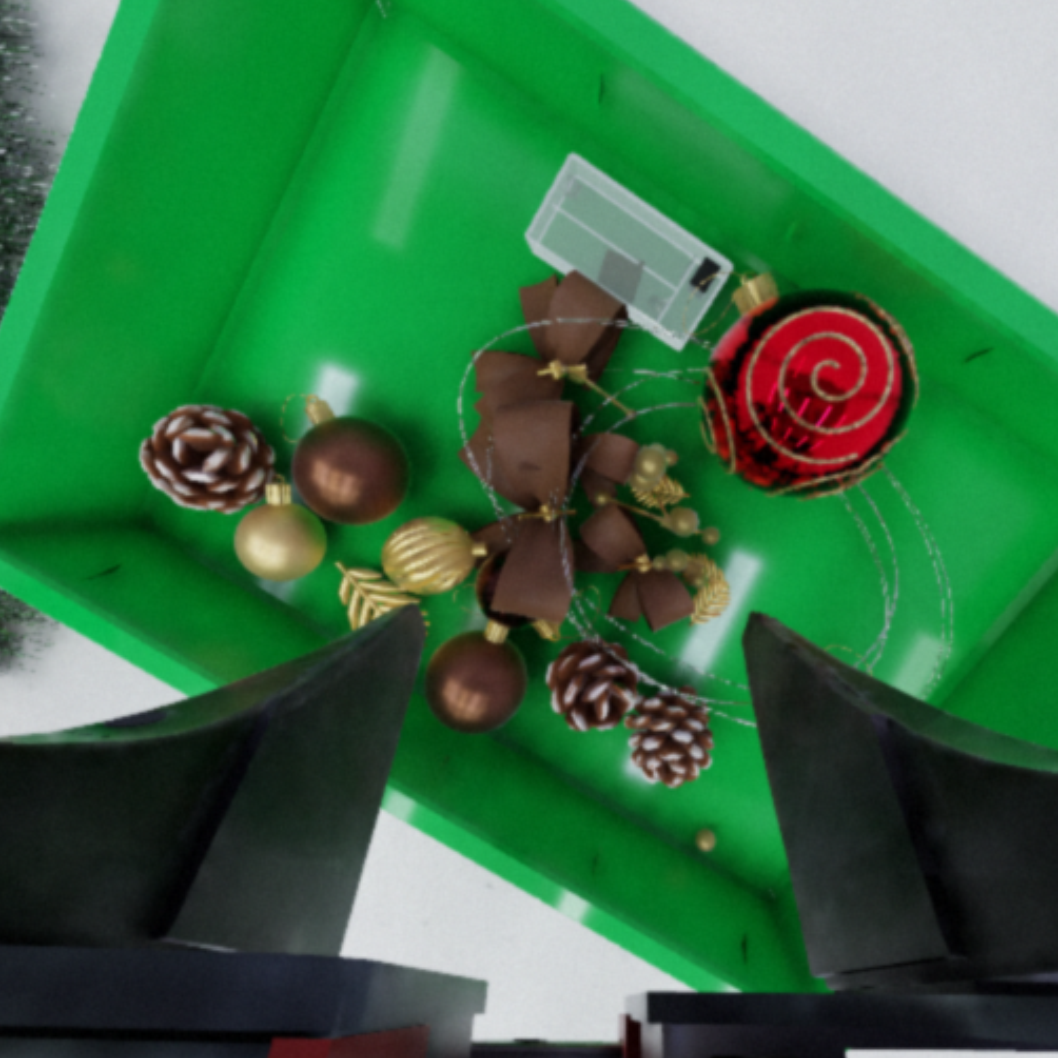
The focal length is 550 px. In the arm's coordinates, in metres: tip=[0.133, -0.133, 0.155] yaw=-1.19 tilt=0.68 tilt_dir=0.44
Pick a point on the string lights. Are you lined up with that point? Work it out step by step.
String lights: at (614, 222)
Spot straight below the gripper: (598, 553)
Gap right in the image ≈ 0.002 m
Gap up in the image ≈ 0.113 m
Image right, in the arm's axes = (cos(yaw), sin(yaw)) = (cos(-1.19), sin(-1.19)) = (0.372, -0.928)
Image up, in the arm's axes = (-sin(yaw), cos(yaw)) = (0.928, 0.372)
Move = gap right × image right + gap up × image up = 0.002 × (0.372, -0.928) + 0.113 × (0.928, 0.372) = (0.106, 0.040) m
Goal = tip + move = (0.133, -0.133) + (0.106, 0.040) = (0.239, -0.093) m
Distance to move = √(0.106² + 0.040²) = 0.113 m
Lined up (within 0.02 m)? 0.113 ≥ 0.02, so no
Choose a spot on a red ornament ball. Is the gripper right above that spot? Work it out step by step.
Red ornament ball: at (825, 397)
Spot straight below the gripper: (598, 553)
Gap right in the image ≈ 0.062 m
Gap up in the image ≈ 0.055 m
Image right, in the arm's axes = (cos(yaw), sin(yaw)) = (cos(-1.19), sin(-1.19)) = (0.372, -0.928)
Image up, in the arm's axes = (-sin(yaw), cos(yaw)) = (0.928, 0.372)
Move = gap right × image right + gap up × image up = 0.062 × (0.372, -0.928) + 0.055 × (0.928, 0.372) = (0.074, -0.037) m
Goal = tip + move = (0.133, -0.133) + (0.074, -0.037) = (0.207, -0.170) m
Distance to move = √(0.074² + (-0.037)²) = 0.083 m
Lined up (within 0.02 m)? 0.083 ≥ 0.02, so no
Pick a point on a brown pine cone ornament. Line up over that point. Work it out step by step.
Brown pine cone ornament: at (234, 471)
Spot straight below the gripper: (598, 553)
Gap right in the image ≈ -0.129 m
Gap up in the image ≈ 0.027 m
Image right, in the arm's axes = (cos(yaw), sin(yaw)) = (cos(-1.19), sin(-1.19)) = (0.372, -0.928)
Image up, in the arm's axes = (-sin(yaw), cos(yaw)) = (0.928, 0.372)
Move = gap right × image right + gap up × image up = -0.129 × (0.372, -0.928) + 0.027 × (0.928, 0.372) = (-0.023, 0.130) m
Goal = tip + move = (0.133, -0.133) + (-0.023, 0.130) = (0.110, -0.003) m
Distance to move = √((-0.023)² + 0.130²) = 0.132 m
Lined up already (within 0.02 m)? 0.132 ≥ 0.02, so no
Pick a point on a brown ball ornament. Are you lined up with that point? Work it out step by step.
Brown ball ornament: at (336, 483)
Spot straight below the gripper: (598, 553)
Gap right in the image ≈ -0.087 m
Gap up in the image ≈ 0.024 m
Image right, in the arm's axes = (cos(yaw), sin(yaw)) = (cos(-1.19), sin(-1.19)) = (0.372, -0.928)
Image up, in the arm's axes = (-sin(yaw), cos(yaw)) = (0.928, 0.372)
Move = gap right × image right + gap up × image up = -0.087 × (0.372, -0.928) + 0.024 × (0.928, 0.372) = (-0.010, 0.090) m
Goal = tip + move = (0.133, -0.133) + (-0.010, 0.090) = (0.123, -0.043) m
Distance to move = √((-0.010)² + 0.090²) = 0.091 m
Lined up (within 0.02 m)? 0.091 ≥ 0.02, so no
